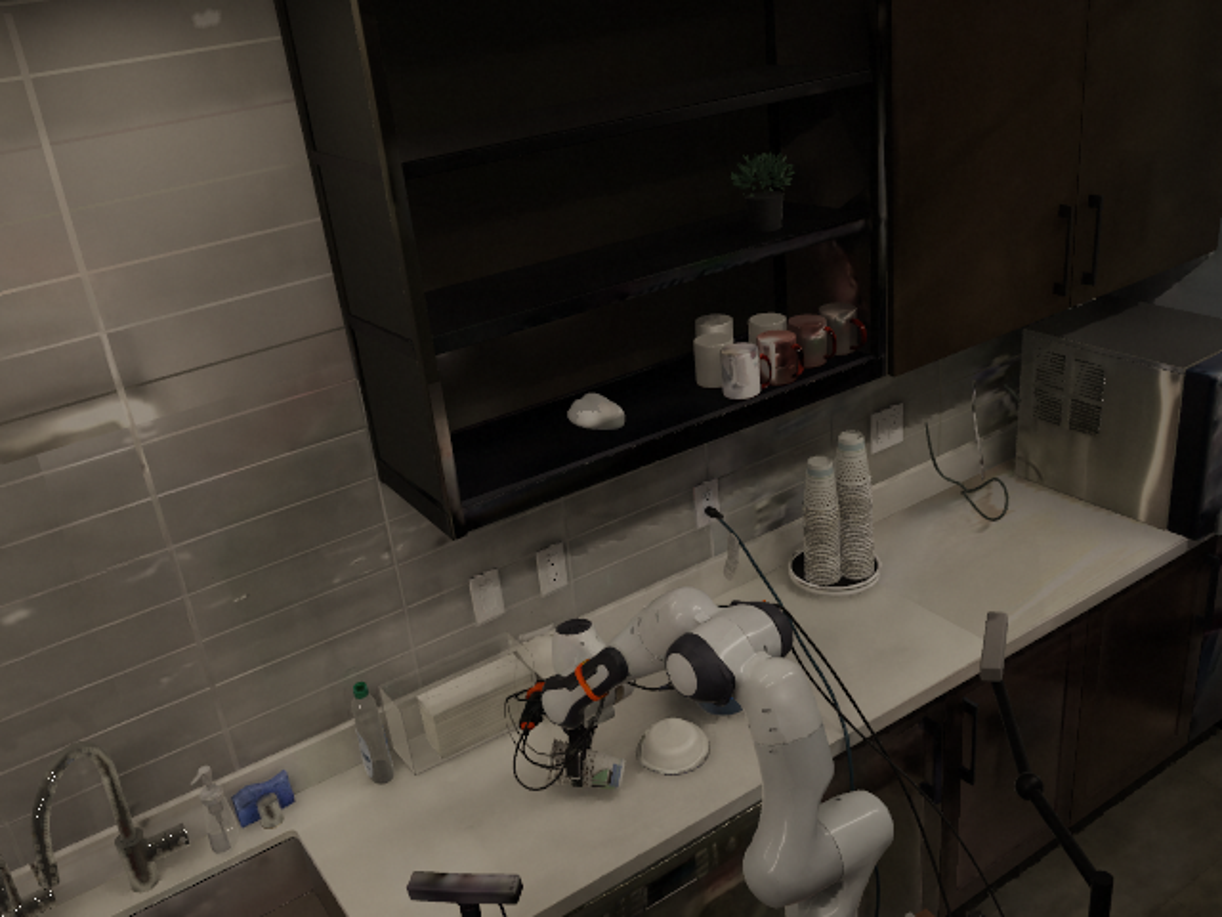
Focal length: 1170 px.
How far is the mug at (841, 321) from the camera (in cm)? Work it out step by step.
Real span ≈ 11.1 cm
Opposite edges: (834, 304), (854, 351)
Apparent span = √((854 - 834)² + (351 - 304)²) = 51 px
Distance from the camera = focal length · real span / apparent span = 1170 · 11.1 / 51 = 254.6 cm
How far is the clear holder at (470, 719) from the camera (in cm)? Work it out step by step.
Real span ≈ 33.4 cm
Opposite edges: (387, 734), (534, 671)
Apparent span = √((534 - 387)² + (734 - 671)²) = 160 px
Distance from the camera = focal length · real span / apparent span = 1170 · 33.4 / 160 = 244.2 cm
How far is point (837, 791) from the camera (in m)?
2.491
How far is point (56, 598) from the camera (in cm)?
202.2
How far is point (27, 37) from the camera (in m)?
1.742
